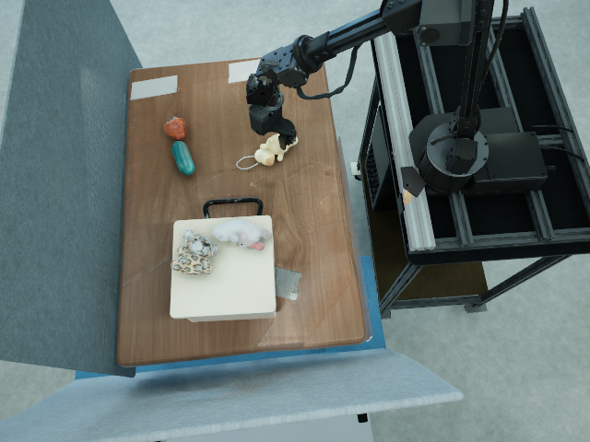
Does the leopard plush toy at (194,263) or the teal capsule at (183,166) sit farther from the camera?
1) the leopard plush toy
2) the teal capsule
2
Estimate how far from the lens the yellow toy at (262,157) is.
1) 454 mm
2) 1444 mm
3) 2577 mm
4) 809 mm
4
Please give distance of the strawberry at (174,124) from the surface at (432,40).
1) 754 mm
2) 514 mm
2
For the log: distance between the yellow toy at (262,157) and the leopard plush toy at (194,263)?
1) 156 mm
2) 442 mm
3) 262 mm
3
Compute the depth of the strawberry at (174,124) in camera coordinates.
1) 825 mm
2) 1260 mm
1
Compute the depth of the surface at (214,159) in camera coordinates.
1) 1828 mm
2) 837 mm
2
